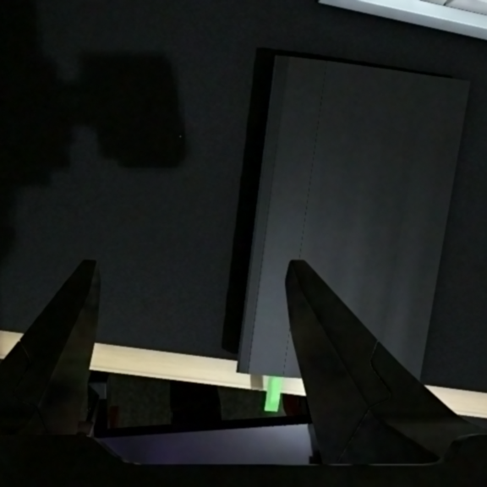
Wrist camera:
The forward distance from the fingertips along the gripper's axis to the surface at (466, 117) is 21 centimeters.
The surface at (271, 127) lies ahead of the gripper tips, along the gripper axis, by 18 centimeters.
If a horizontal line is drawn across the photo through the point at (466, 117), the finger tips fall below it.
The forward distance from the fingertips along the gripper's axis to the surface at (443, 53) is 24 centimeters.
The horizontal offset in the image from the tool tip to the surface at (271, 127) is 6 centimeters right.
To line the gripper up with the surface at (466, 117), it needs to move 20 centimeters right.
